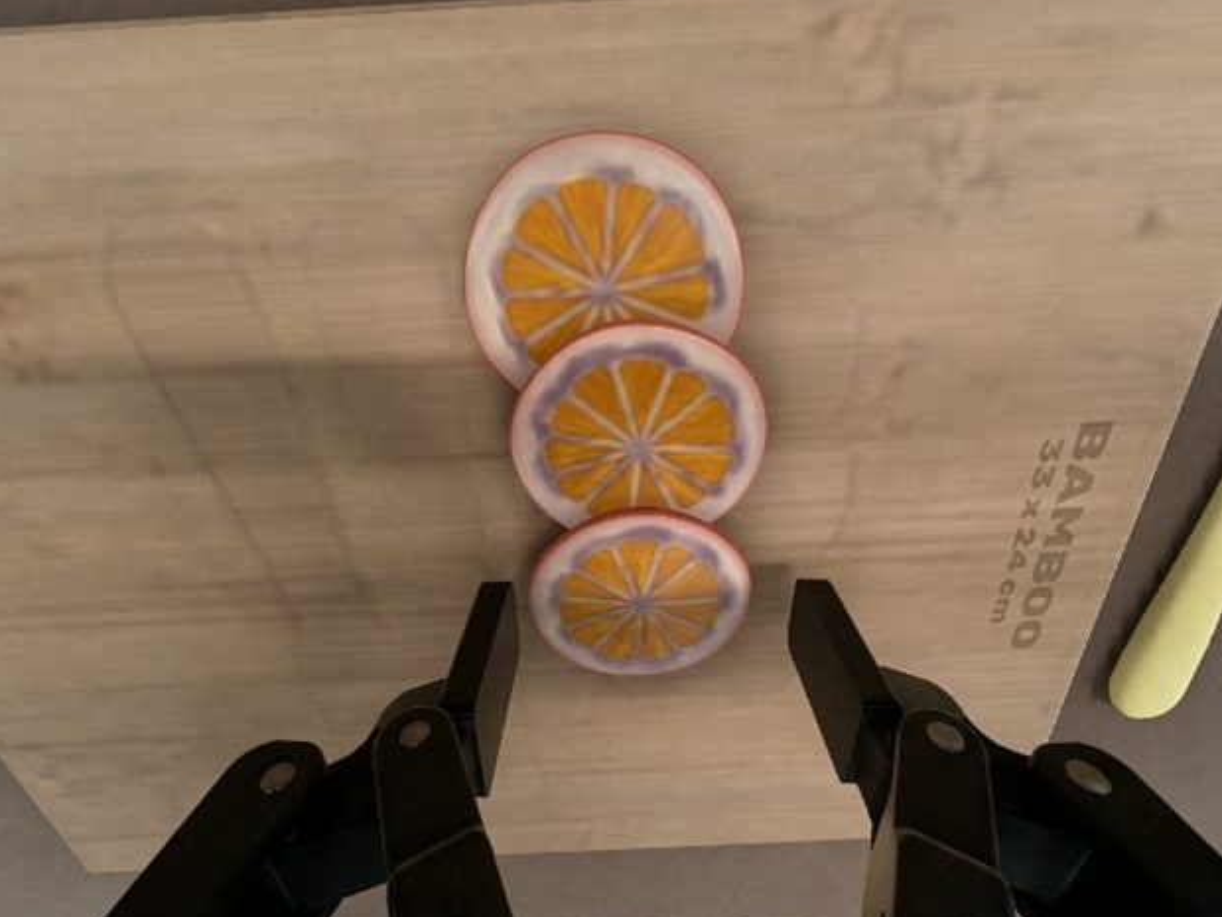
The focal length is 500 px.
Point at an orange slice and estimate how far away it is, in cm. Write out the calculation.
Location: (686, 600)
Edge pixels: (528, 590), (750, 590)
Span in pixels = 750 − 528 = 222 px
Actual span ≈ 5.5 cm
Distance = focal length × actual span ÷ span in pixels = 500 × 5.5 ÷ 222 = 12.4 cm
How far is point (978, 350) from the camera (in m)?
0.109
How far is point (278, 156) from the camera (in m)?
0.094
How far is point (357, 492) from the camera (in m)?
0.121
